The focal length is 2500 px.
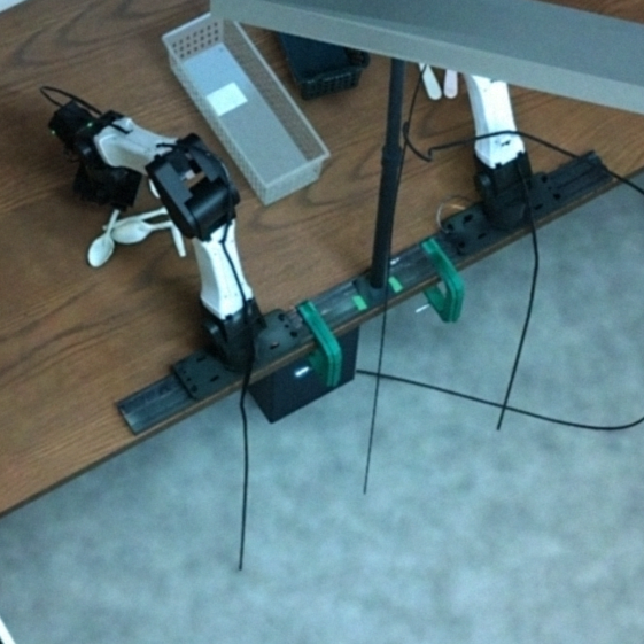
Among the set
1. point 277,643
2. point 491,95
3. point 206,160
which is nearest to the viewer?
point 206,160

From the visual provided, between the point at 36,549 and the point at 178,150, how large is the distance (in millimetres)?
1224

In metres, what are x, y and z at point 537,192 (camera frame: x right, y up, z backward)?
(0.353, 0.212, -4.081)

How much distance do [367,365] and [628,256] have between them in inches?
22.52

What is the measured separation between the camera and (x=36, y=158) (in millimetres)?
4114

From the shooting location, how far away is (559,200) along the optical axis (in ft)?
13.371

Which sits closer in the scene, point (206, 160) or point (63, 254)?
point (206, 160)

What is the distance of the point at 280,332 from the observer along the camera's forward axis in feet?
12.958

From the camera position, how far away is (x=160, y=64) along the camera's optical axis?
13.793 feet

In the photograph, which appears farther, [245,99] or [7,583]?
[7,583]

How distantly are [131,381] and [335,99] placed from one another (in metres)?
0.620

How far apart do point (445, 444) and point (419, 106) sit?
0.803m

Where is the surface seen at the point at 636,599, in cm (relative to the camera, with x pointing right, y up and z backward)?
(57.9, -51.1, -459.8)

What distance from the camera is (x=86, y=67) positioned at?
4.197m

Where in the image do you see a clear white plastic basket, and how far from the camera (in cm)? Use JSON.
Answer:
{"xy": [211, 75], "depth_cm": 419.5}

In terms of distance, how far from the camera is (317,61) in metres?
4.215

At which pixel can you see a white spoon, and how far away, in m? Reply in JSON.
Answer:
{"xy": [139, 232], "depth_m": 4.043}

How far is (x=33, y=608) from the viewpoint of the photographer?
454.5 cm

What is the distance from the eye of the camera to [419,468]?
4698mm
